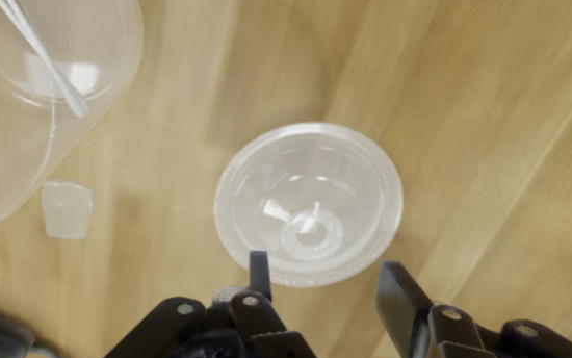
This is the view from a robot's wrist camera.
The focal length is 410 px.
The camera sees the surface at (105, 223) at a depth of 21 cm.
Along the camera's viewing axis, the clear plastic lid at pixel (306, 195) is 19 cm out.
Relative to the camera, the surface at (392, 54) sits at a depth of 19 cm.
In the depth comparison of the surface at (55, 338) and the surface at (380, 18), the closer one is the surface at (380, 18).
The surface at (290, 54) sits 18 cm from the camera.
